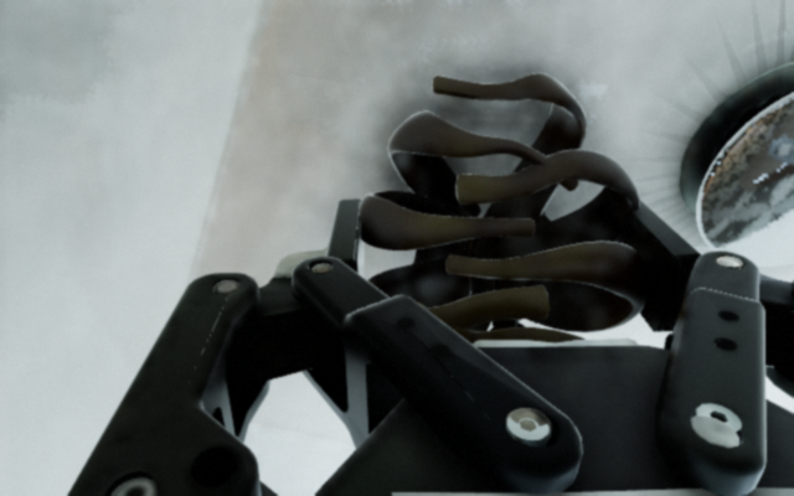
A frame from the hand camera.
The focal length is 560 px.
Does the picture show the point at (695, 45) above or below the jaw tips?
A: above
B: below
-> A
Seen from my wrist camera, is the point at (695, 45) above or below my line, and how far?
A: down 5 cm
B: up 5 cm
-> B
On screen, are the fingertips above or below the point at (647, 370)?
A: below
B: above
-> B
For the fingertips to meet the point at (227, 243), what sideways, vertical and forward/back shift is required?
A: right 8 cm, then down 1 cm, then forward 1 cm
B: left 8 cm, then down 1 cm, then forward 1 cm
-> B
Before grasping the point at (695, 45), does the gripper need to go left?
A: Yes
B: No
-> B
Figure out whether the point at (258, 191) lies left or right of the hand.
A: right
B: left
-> B
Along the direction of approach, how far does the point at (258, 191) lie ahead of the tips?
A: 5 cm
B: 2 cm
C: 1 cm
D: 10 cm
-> C
